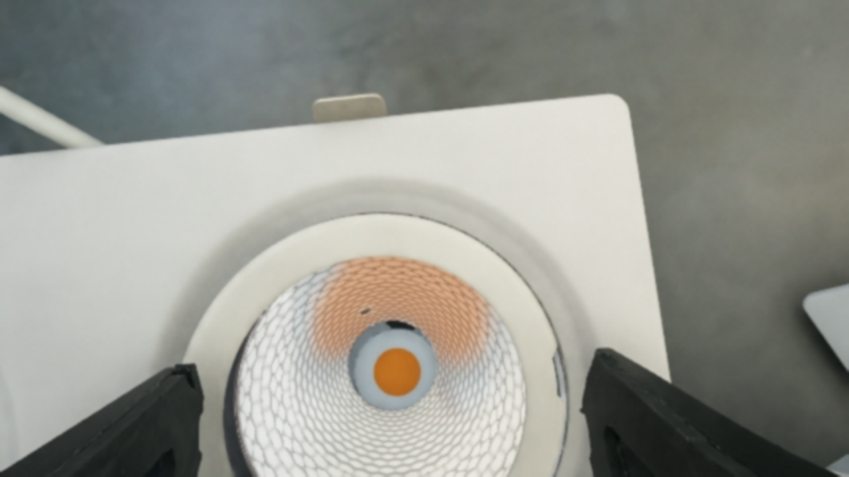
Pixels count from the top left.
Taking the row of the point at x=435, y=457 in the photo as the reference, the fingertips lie above it.
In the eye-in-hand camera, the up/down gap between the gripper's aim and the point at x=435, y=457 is 5.3 cm down.
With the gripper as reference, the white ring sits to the left.
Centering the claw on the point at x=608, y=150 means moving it 5.2 cm right and 2.8 cm up.
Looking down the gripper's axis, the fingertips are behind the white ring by 1.3 cm.
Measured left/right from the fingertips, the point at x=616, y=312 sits 5.2 cm right.
